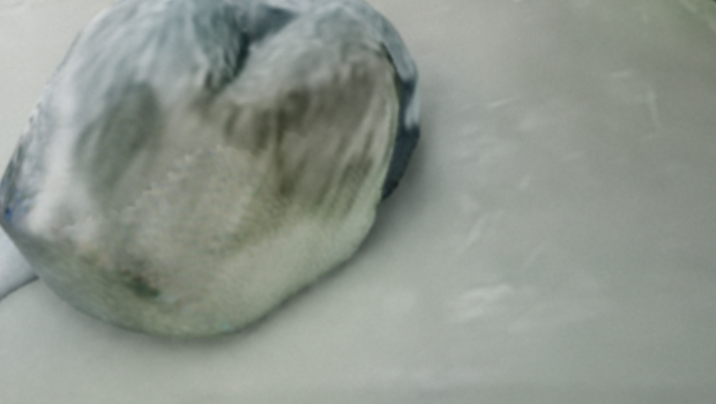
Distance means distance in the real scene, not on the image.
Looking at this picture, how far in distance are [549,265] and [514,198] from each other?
3.3 centimetres

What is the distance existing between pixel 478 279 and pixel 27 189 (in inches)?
6.50

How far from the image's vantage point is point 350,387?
28.9 centimetres

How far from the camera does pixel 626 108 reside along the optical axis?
0.363 m

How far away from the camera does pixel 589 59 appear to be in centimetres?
38.2

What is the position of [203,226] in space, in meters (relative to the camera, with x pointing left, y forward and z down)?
(0.053, 0.281, 0.008)

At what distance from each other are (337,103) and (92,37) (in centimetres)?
9.2

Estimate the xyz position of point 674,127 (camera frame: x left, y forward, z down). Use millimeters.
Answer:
(-124, 354, -29)

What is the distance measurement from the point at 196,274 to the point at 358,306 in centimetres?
6.3

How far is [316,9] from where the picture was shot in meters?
0.322

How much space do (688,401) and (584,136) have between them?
11.8 cm

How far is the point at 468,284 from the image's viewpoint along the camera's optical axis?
1.024 feet

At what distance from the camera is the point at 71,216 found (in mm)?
267

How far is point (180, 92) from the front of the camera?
0.281 m

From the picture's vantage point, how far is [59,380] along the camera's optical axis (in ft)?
0.989

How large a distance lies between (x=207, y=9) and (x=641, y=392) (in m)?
0.198

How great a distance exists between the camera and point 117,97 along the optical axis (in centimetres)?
27.8

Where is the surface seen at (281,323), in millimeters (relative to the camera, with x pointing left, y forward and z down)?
(29, 307, 45)
